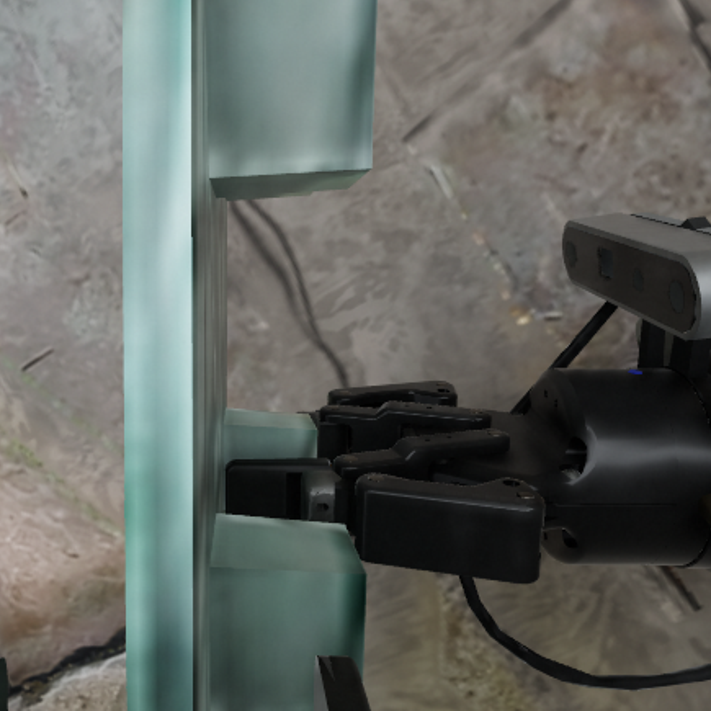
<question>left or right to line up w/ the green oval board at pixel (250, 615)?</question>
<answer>The green oval board? right.</answer>
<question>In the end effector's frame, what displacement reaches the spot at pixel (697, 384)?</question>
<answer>Roughly 18.2cm right, 3.0cm up and 17.6cm forward.</answer>
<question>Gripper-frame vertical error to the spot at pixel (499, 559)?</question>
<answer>Go 1.9cm down.</answer>
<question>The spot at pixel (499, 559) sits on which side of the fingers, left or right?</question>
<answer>It's right for the spot at pixel (499, 559).</answer>
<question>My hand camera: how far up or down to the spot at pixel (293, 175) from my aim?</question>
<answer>I'd say 9.5cm up.</answer>
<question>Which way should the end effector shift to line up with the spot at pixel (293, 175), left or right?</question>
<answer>My answer: right.</answer>
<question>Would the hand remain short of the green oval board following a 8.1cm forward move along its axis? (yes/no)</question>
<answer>No</answer>
